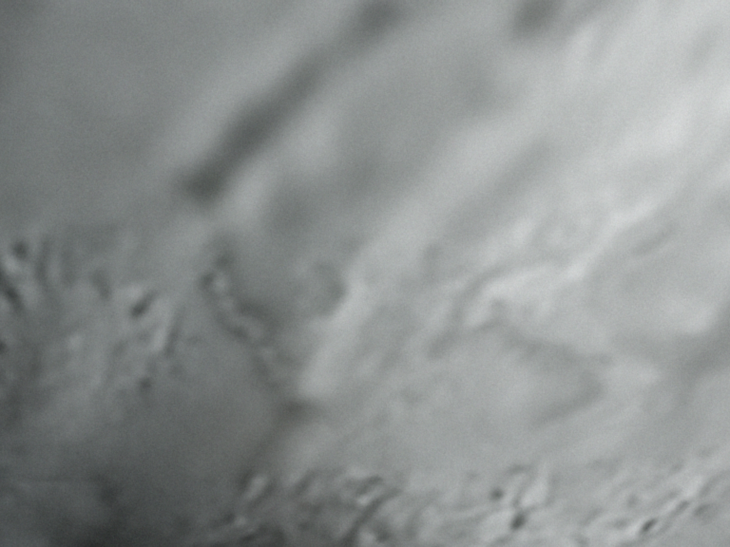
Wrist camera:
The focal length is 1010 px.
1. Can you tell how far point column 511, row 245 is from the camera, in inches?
3in
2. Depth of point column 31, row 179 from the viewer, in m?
0.08m
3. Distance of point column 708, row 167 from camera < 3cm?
no
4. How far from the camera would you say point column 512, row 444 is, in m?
0.09m
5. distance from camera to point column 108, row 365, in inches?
3in
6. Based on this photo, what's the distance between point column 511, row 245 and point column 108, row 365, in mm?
37mm
